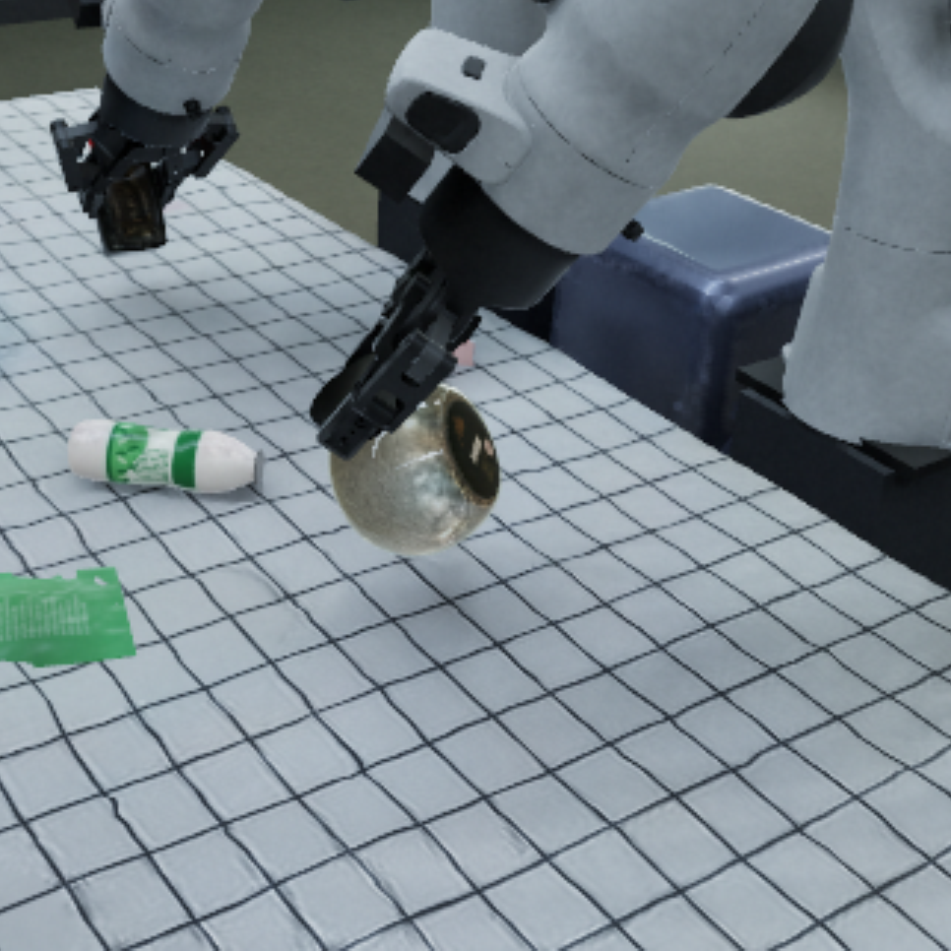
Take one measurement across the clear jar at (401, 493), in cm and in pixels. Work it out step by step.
Actual size ≈ 9.4 cm
Endpoints: (349, 525), (492, 438)
Apparent size = √((492 − 349)² + (525 − 438)²) = 167 px
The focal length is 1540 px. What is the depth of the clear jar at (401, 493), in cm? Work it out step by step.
Distance from the camera = focal length × actual size ÷ apparent size = 1540 × 9.4 ÷ 167 = 86.7 cm
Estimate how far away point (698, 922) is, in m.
0.67
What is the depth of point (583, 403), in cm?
109.2
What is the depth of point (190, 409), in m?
1.05
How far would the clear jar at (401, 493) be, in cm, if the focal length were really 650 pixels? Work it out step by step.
Distance from the camera = focal length × actual size ÷ apparent size = 650 × 9.4 ÷ 167 = 36.6 cm
